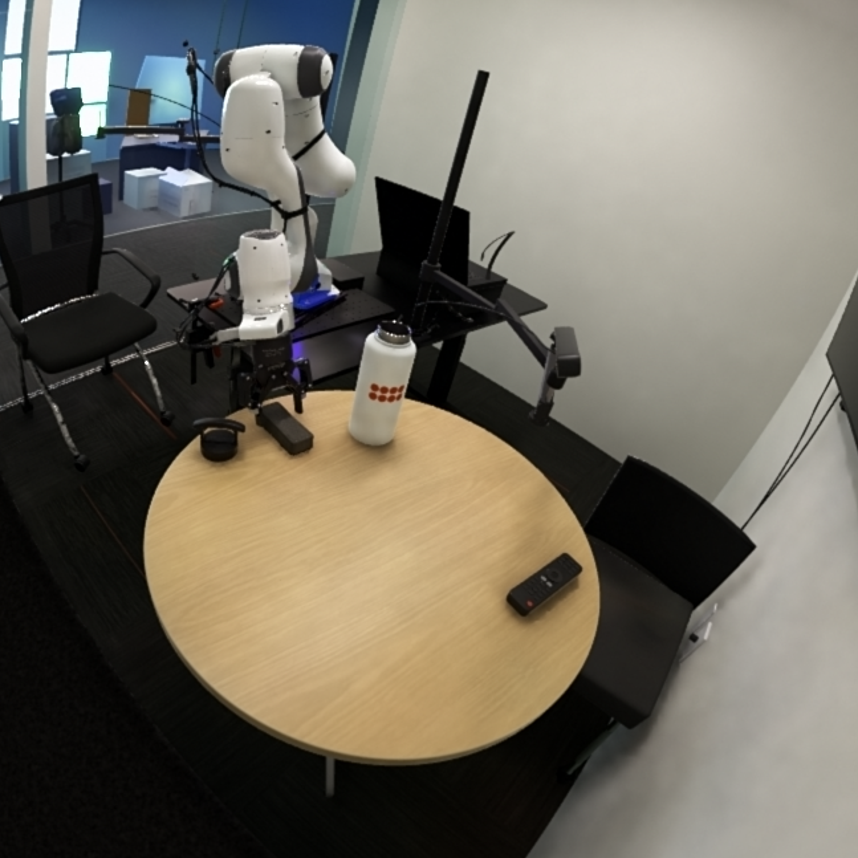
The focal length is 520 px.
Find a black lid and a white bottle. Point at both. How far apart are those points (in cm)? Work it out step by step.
Black lid: pixel (211, 450), depth ≈ 84.9 cm
White bottle: pixel (386, 379), depth ≈ 88.5 cm
Gap in the image plane ≈ 32.5 cm
Depth gap = 88.5 − 84.9 = 3.6 cm
Total distance = √(gap in the image plane² + depth gap²) = √(32.5² + 3.6²) = 32.7 cm
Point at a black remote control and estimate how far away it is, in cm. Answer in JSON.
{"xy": [556, 580], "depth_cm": 80.3}
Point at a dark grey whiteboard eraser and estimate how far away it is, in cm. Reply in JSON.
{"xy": [287, 435], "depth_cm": 91.0}
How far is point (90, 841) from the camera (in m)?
0.838
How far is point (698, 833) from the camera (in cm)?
51.2
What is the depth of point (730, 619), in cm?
100.9
